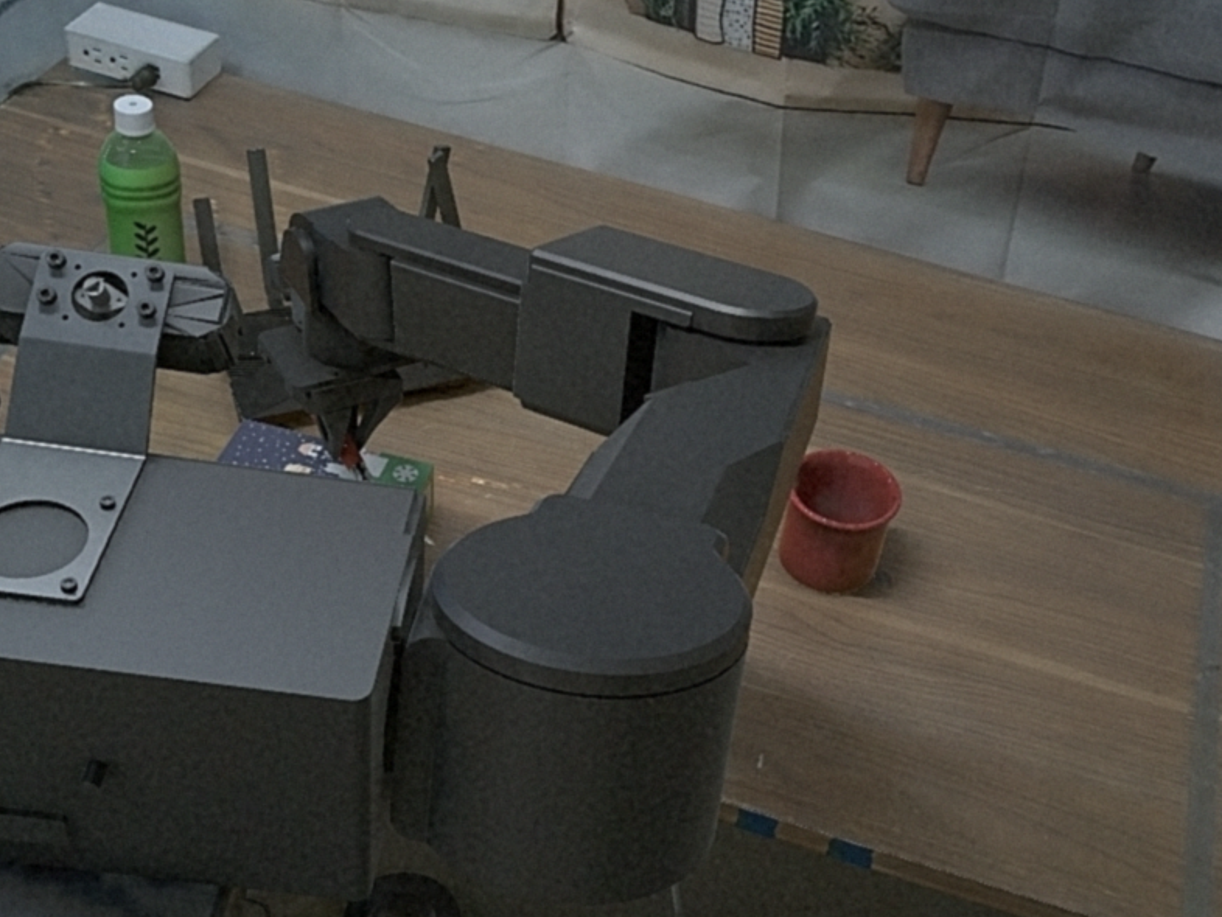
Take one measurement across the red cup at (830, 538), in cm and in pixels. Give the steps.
Real size ≈ 11.4 cm
Endpoints: (813, 588), (861, 455)
Size in pixels = √((861 - 813)² + (588 - 455)²) = 141 px
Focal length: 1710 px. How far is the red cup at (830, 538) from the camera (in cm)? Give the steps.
Depth = focal length × real size / size in pixels = 1710 × 11.4 / 141 = 138.3 cm
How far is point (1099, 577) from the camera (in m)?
1.426
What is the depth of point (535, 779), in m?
0.603
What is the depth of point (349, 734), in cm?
58.4
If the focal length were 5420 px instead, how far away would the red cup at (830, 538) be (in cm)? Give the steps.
Depth = focal length × real size / size in pixels = 5420 × 11.4 / 141 = 438.2 cm
